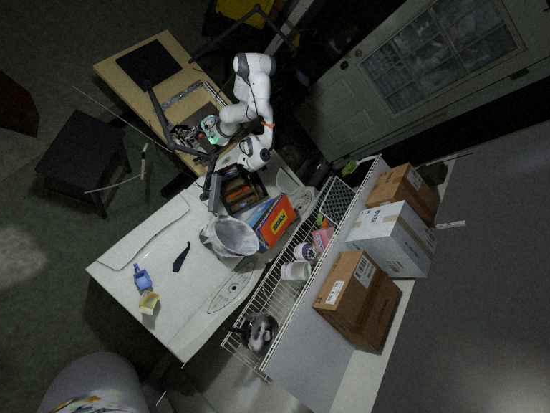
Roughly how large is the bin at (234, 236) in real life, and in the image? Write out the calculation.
Real size ≈ 30.4 cm
Opposite edges: (206, 224), (255, 252)
Apparent size = √((255 - 206)² + (252 - 224)²) = 56 px
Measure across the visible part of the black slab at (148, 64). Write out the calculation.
Real size ≈ 25.1 cm
Opposite edges: (138, 48), (159, 83)
Apparent size = √((159 - 138)² + (83 - 48)²) = 41 px
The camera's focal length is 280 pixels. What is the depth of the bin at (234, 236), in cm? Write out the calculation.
Distance = focal length · real size / apparent size = 280 · 30.4 / 56 = 152.0 cm
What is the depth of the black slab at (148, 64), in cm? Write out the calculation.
Distance = focal length · real size / apparent size = 280 · 25.1 / 41 = 171.4 cm
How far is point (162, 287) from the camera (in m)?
1.488
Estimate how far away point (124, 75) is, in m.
1.751
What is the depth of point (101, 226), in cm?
222.9
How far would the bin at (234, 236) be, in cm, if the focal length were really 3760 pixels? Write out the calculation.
Distance = focal length · real size / apparent size = 3760 · 30.4 / 56 = 2041.1 cm
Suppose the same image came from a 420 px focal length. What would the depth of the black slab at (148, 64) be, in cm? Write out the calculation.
Distance = focal length · real size / apparent size = 420 · 25.1 / 41 = 257.1 cm
